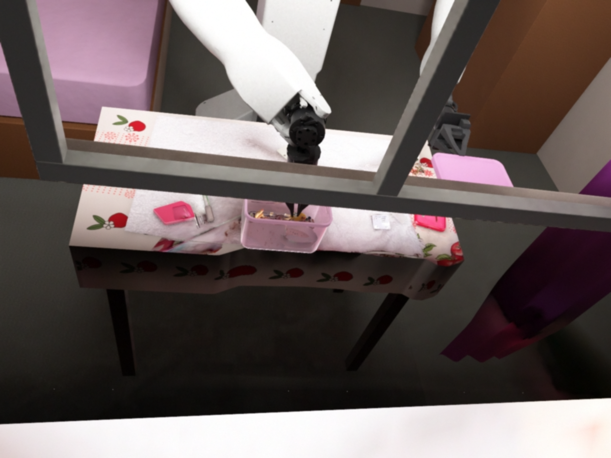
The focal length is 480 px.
Prompt: From this vantage point, how far off is point [163, 54]? [m] Answer in JSON.
Response: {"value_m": 2.28}

Prompt: From this vantage point, how far off is the pink plastic case at pixel [184, 209]? [m] Answer in JSON.
Response: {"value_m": 1.01}

Prompt: From this vantage point, how far off is point [598, 10]? [m] Answer in JSON.
Response: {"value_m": 2.09}

Prompt: From this vantage point, how far off is point [288, 361]? [m] Answer in JSON.
Response: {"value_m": 1.64}

Prompt: From this vantage point, how far off is point [215, 200]? [m] Answer in JSON.
Response: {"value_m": 1.06}

